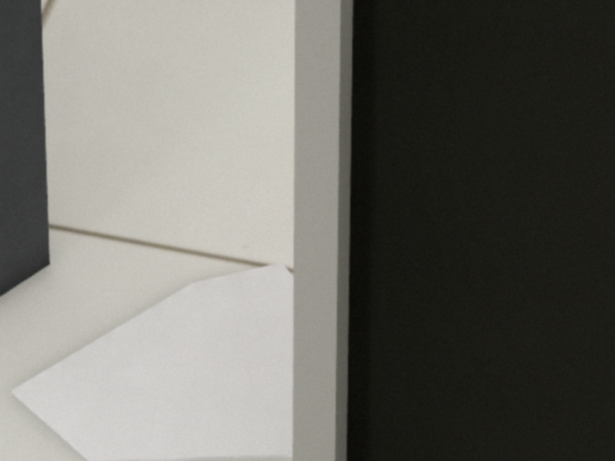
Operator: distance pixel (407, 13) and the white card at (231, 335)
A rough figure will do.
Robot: It comes to 0.7 m.
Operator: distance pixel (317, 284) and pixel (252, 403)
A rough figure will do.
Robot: It comes to 0.6 m.
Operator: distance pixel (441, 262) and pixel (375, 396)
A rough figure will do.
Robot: It comes to 0.1 m.
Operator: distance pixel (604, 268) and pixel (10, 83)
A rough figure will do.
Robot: It comes to 0.7 m.
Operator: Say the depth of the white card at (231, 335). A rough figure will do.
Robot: 3.7 m.
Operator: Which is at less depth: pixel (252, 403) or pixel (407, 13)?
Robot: Pixel (407, 13).
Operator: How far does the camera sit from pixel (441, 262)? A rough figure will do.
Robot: 3.1 m, roughly.
